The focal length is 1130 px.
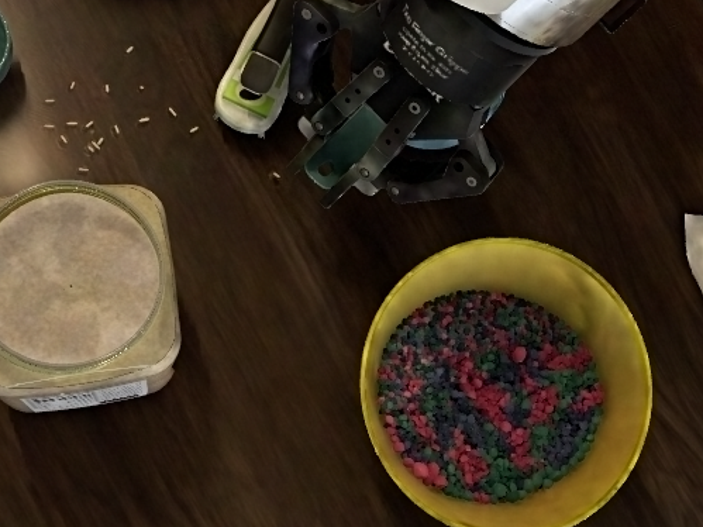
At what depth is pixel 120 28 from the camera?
708mm

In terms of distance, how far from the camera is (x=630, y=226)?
746mm

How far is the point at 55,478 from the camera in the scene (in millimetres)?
649

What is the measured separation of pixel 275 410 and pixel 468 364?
11.9 cm

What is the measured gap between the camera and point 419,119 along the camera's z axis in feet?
1.835

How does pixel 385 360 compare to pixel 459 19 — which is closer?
pixel 459 19

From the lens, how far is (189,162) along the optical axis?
2.295 ft

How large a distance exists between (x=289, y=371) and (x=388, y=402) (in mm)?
68

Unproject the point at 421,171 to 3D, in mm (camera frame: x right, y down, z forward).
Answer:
(38, -50, 609)

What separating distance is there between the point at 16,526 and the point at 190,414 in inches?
4.44

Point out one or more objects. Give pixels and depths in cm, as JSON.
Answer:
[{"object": "yellow bowl", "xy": [524, 258], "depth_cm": 67.2}, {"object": "large beige jar", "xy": [41, 258], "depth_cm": 55.4}]

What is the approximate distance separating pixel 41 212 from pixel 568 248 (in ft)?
1.127

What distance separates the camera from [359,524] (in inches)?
26.58

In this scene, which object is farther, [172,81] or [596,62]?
[596,62]

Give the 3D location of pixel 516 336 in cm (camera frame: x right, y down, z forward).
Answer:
(10.2, 4.5, 69.4)

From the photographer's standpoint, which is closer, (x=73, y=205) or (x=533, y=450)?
(x=73, y=205)

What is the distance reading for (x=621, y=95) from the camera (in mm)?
765

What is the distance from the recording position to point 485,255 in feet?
2.192
